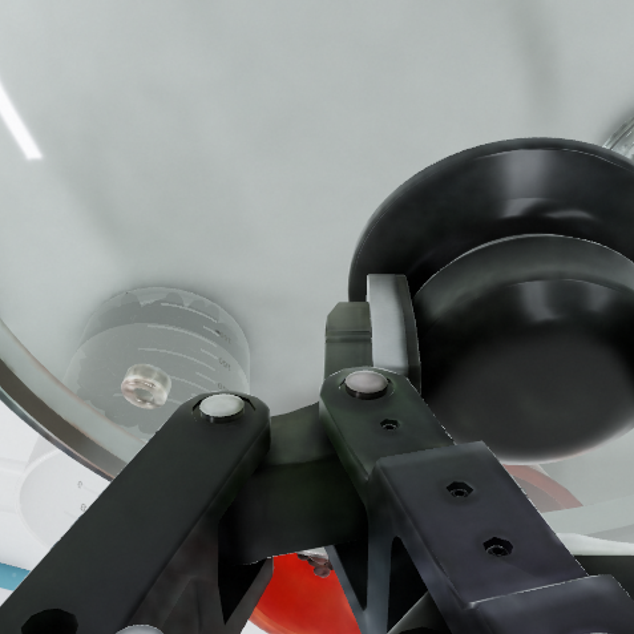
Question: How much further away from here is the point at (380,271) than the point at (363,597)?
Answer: Looks like 5.0 cm.

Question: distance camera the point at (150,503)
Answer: Close to 10.1 cm.

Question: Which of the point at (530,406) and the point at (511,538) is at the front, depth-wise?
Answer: The point at (511,538) is closer to the camera.

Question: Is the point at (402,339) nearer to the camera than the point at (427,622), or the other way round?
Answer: The point at (427,622), it seems.

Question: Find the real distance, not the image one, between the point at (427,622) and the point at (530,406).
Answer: About 7.1 cm apart.

